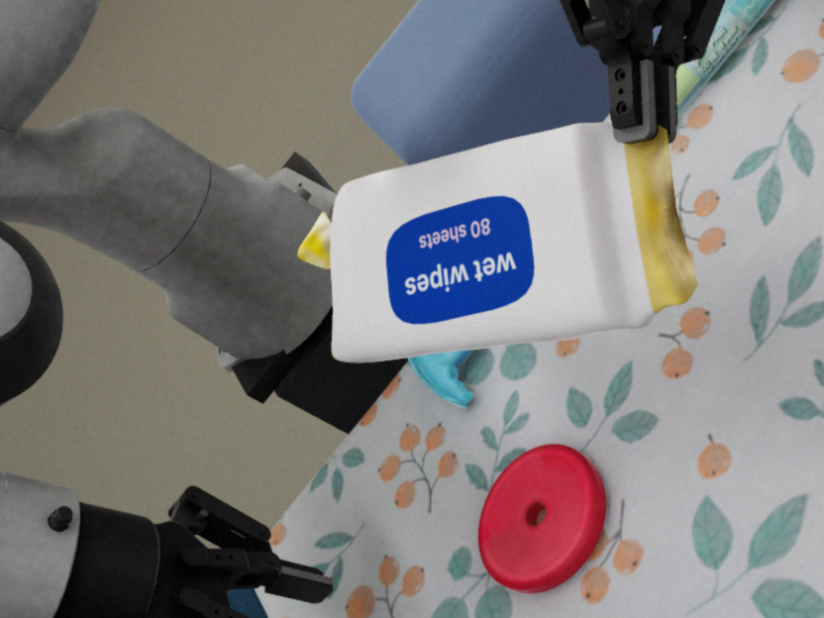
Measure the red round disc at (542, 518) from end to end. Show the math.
Real size ≈ 9.7 cm
Edge pixels: (508, 588), (576, 450)
Apparent size = sqrt((576 - 508)^2 + (588 - 450)^2) = 154 px
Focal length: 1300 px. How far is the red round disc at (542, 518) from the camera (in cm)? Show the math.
Depth = focal length * real size / apparent size = 1300 * 9.7 / 154 = 81.9 cm
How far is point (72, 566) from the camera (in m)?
0.681
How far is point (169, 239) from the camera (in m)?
1.015
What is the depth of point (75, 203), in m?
0.969
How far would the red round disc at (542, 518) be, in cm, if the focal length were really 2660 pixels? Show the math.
Depth = focal length * real size / apparent size = 2660 * 9.7 / 154 = 167.5 cm
